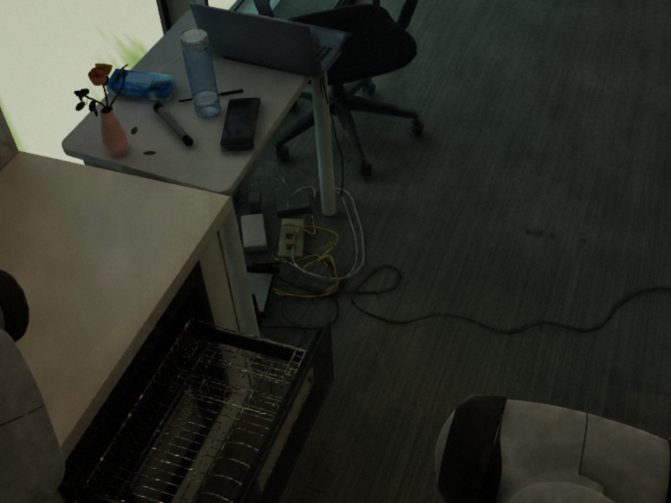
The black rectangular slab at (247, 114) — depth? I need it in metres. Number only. 2.20
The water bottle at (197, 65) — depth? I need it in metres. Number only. 2.10
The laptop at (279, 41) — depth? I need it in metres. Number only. 2.27
